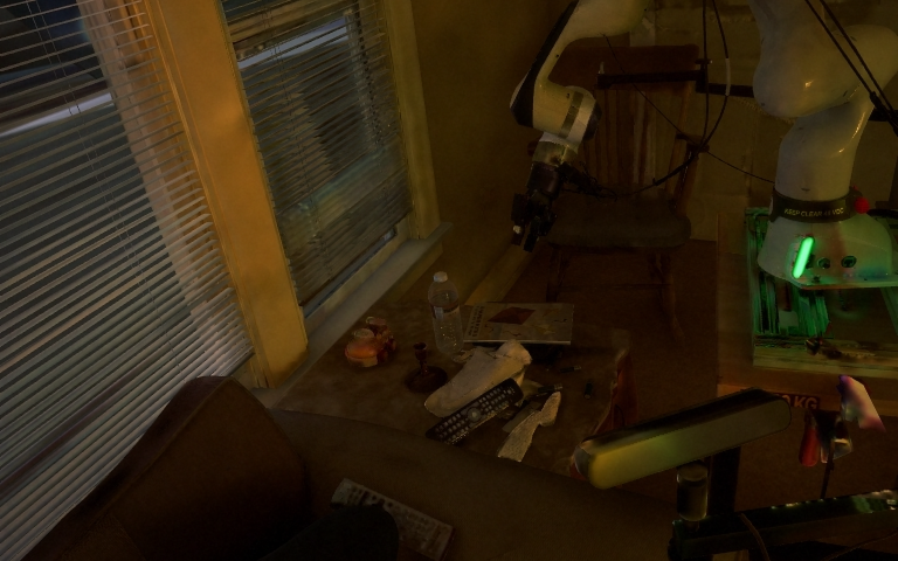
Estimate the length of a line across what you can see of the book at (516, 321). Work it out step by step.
Physical span: about 22.6 cm
Opposite edges: (468, 321), (571, 323)
Span in the image = sqrt((571 - 468)^2 + (323 - 321)^2) = 103 px
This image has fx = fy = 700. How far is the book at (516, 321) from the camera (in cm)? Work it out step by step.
Depth = focal length * physical span / span in the image = 700 * 22.6 / 103 = 153.6 cm
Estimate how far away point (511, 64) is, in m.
2.623
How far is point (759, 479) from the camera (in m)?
1.891
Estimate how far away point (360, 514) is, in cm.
86.8
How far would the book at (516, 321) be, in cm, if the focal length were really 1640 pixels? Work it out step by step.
Depth = focal length * physical span / span in the image = 1640 * 22.6 / 103 = 359.8 cm
